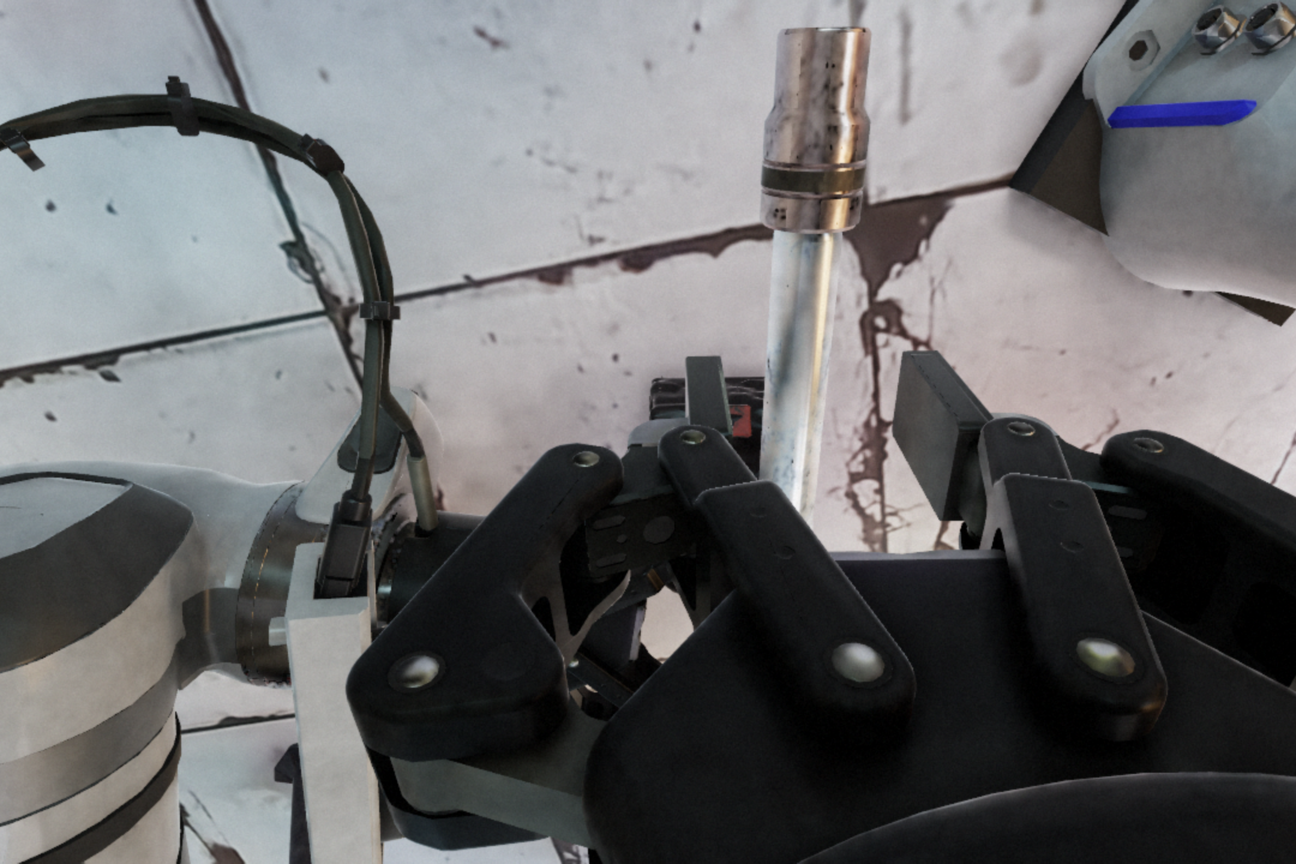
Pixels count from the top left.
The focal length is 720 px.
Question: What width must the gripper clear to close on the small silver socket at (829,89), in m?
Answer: Something like 0.021 m.

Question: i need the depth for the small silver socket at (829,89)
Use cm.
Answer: About 14.0 cm.

